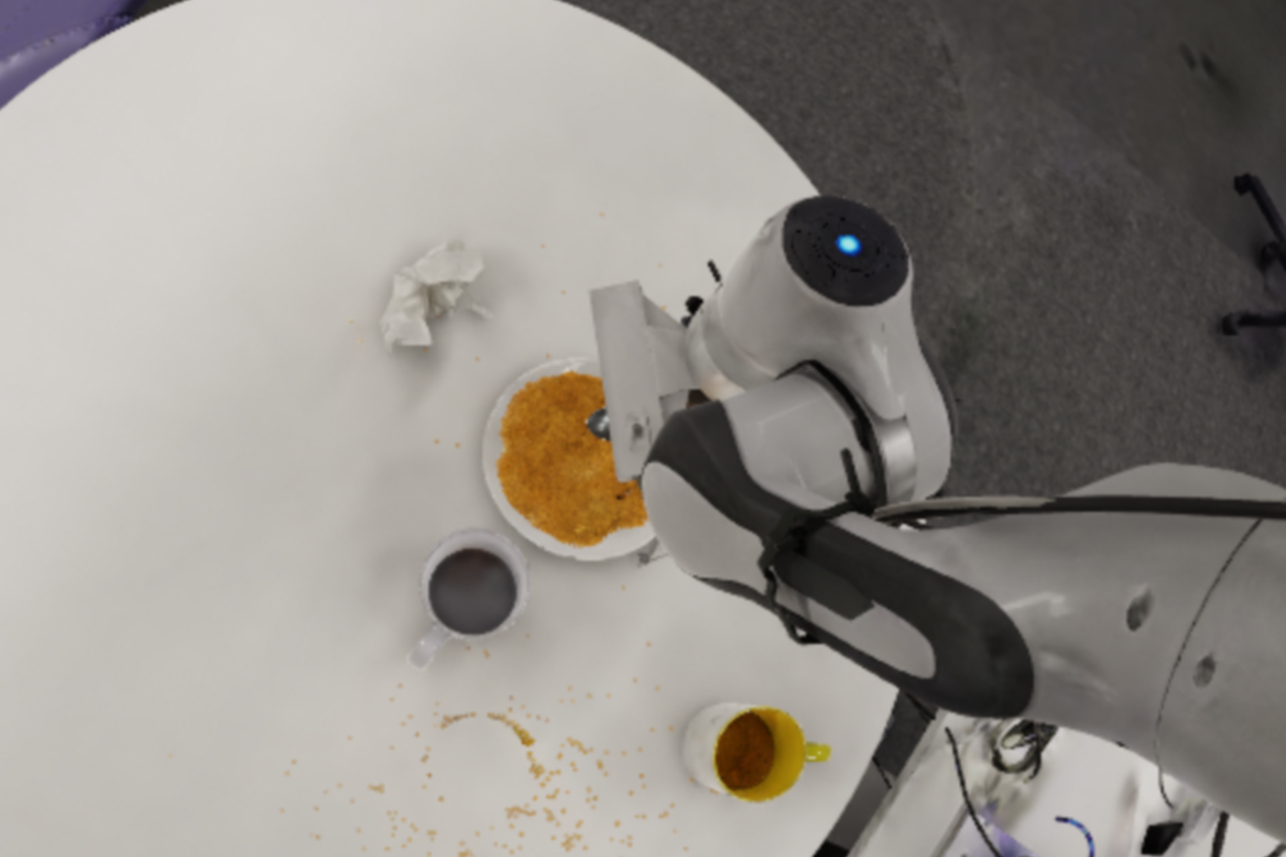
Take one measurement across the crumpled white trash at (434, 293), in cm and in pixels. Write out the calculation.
Physical size ≈ 9.6 cm
Edge pixels: (382, 317), (477, 275)
Apparent size = √((477 − 382)² + (317 − 275)²) = 104 px
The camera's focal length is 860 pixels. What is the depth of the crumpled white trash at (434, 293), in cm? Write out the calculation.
Depth = focal length × physical size / apparent size = 860 × 9.6 / 104 = 79.4 cm
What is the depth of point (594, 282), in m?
0.855
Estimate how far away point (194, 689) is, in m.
0.686
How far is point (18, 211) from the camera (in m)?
0.790
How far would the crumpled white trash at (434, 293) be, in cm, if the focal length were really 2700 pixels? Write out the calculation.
Depth = focal length × physical size / apparent size = 2700 × 9.6 / 104 = 249.2 cm
